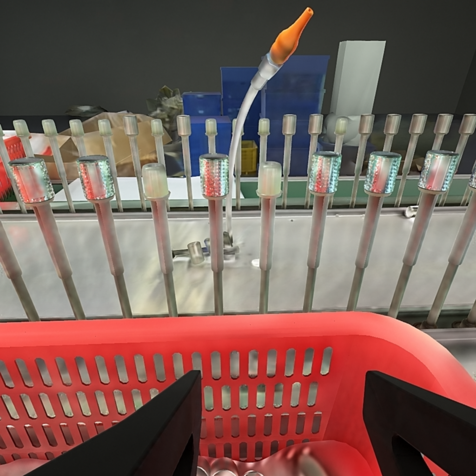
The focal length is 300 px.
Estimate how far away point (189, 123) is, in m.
0.58
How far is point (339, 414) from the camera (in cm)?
24.9
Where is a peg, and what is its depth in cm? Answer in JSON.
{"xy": [154, 177], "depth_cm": 25.9}
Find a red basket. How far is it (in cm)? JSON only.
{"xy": [227, 333], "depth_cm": 21.0}
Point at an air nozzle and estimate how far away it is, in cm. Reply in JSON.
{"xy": [285, 40], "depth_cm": 25.6}
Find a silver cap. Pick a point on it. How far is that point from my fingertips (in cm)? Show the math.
Where the fingertips would meet: pixel (282, 392), depth ≈ 8.0 cm
Silver cap: pixel (26, 168), depth ≈ 24.2 cm
Forward = object depth - fingertip depth = 24.2 - 8.0 = 16.2 cm
Right of the fingertips ≈ -18.0 cm
Down from the fingertips ≈ -9.6 cm
Total distance = √(forward² + right² + down²) = √(16.2² + (-18.0)² + (-9.6)²) = 26.0 cm
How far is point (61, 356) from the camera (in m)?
0.21
